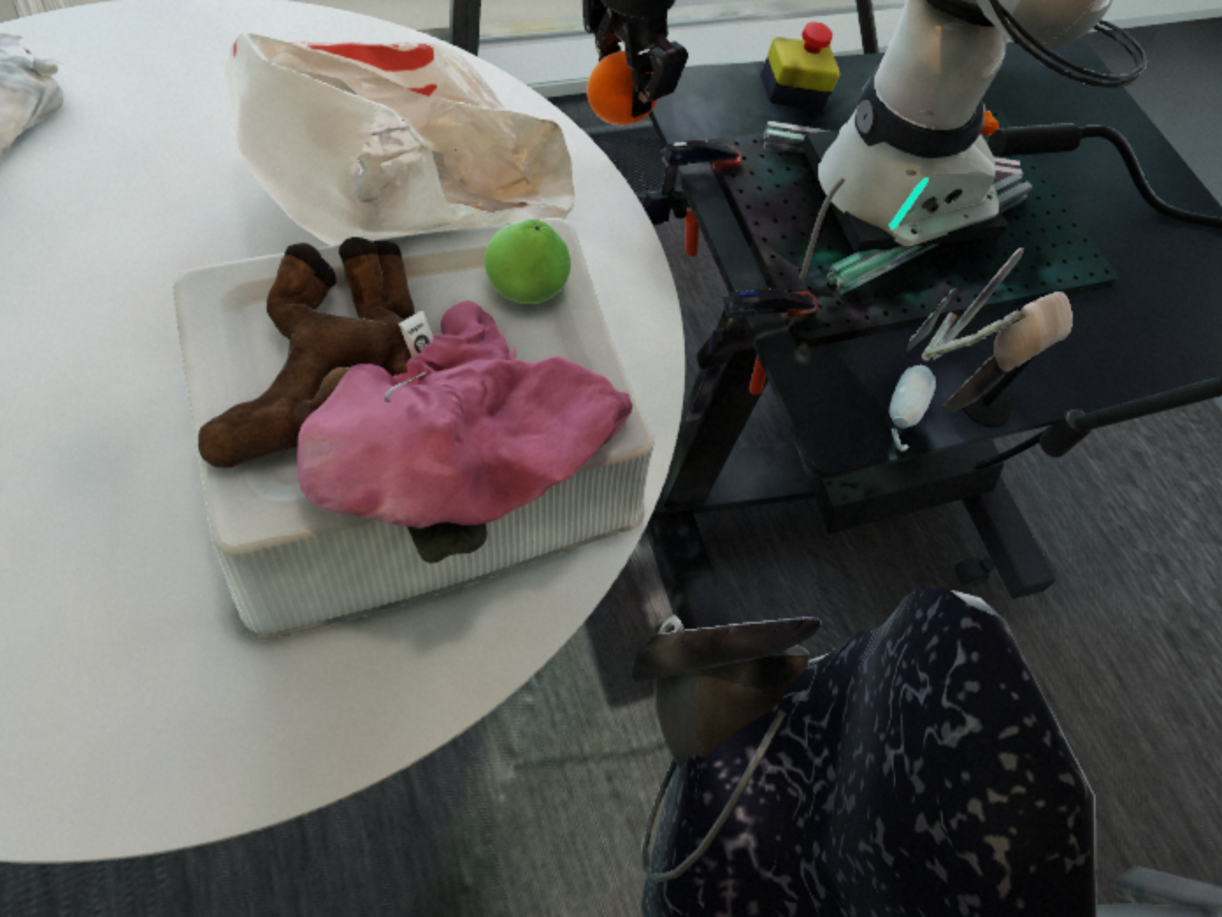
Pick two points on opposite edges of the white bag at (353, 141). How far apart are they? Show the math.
Actual span ~ 35.1 cm
Opposite edges: (235, 135), (570, 154)
Apparent span = sqrt((570 - 235)**2 + (154 - 135)**2) = 336 px
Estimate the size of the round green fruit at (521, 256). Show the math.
Actual span ~ 7.7 cm
Opposite edges: (497, 232), (558, 293)
Apparent span = sqrt((558 - 497)**2 + (293 - 232)**2) = 86 px
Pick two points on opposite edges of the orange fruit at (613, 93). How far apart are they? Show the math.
Actual span ~ 6.7 cm
Opposite edges: (599, 61), (627, 124)
Apparent span = sqrt((627 - 599)**2 + (124 - 61)**2) = 69 px
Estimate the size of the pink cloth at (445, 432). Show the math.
Actual span ~ 21.6 cm
Opposite edges: (321, 507), (566, 359)
Apparent span = sqrt((566 - 321)**2 + (507 - 359)**2) = 286 px
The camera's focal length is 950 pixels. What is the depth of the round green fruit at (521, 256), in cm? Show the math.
Depth = focal length * actual span / apparent span = 950 * 7.7 / 86 = 85.1 cm
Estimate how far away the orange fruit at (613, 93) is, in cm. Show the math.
Depth = focal length * actual span / apparent span = 950 * 6.7 / 69 = 92.2 cm
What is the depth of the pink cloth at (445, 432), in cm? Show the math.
Depth = focal length * actual span / apparent span = 950 * 21.6 / 286 = 71.7 cm
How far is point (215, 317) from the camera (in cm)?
79.9
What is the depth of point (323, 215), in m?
0.871
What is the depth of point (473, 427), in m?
0.733
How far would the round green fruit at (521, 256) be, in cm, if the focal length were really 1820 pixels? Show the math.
Depth = focal length * actual span / apparent span = 1820 * 7.7 / 86 = 163.0 cm
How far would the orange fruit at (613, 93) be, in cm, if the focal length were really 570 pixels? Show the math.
Depth = focal length * actual span / apparent span = 570 * 6.7 / 69 = 55.3 cm
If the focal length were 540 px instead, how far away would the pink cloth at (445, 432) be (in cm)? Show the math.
Depth = focal length * actual span / apparent span = 540 * 21.6 / 286 = 40.8 cm
